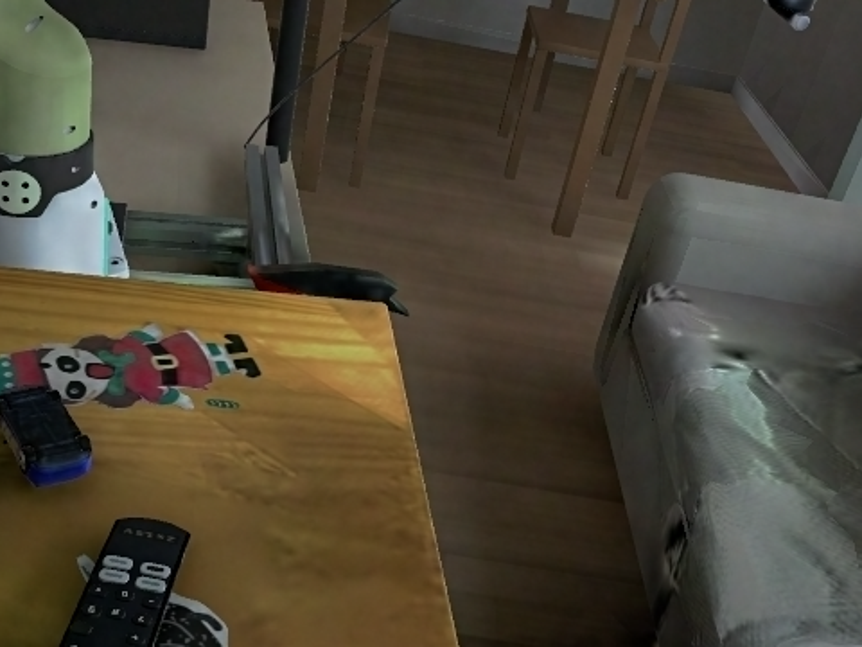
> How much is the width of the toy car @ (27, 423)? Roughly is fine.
Approximately 0.03m
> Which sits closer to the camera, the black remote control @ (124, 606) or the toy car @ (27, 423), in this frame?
The black remote control
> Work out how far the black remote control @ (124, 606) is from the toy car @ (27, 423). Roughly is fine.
Approximately 0.13m
